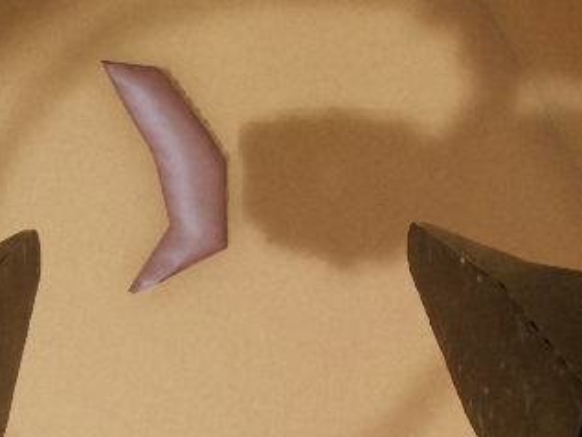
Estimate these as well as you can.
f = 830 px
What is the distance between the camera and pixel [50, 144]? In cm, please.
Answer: Its depth is about 23.6 cm.
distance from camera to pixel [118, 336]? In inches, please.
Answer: Estimated at 9.5 in.
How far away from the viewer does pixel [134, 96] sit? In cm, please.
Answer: Its depth is about 23.2 cm.
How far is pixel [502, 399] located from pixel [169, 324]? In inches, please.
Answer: The distance is about 6.3 in.
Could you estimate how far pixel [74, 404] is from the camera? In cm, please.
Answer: 24.0 cm from the camera.
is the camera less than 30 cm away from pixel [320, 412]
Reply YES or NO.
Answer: YES.
